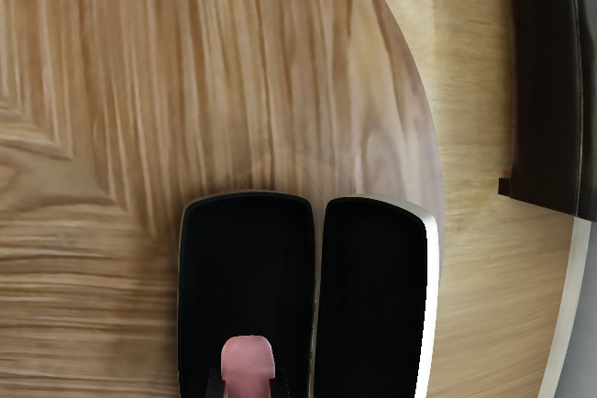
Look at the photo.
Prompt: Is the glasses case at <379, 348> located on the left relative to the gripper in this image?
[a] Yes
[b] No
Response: b

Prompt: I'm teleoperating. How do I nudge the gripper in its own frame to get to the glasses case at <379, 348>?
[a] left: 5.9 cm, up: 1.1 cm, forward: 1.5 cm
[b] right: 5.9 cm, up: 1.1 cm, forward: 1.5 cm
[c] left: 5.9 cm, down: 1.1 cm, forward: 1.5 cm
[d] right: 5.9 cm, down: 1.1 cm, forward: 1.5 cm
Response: b

